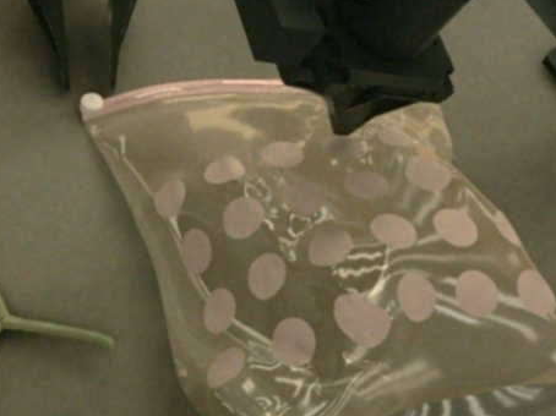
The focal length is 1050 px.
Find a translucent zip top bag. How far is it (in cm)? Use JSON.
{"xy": [368, 343], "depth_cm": 57.2}
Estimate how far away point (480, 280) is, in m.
0.595
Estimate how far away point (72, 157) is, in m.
0.734
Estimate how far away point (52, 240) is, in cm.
70.1
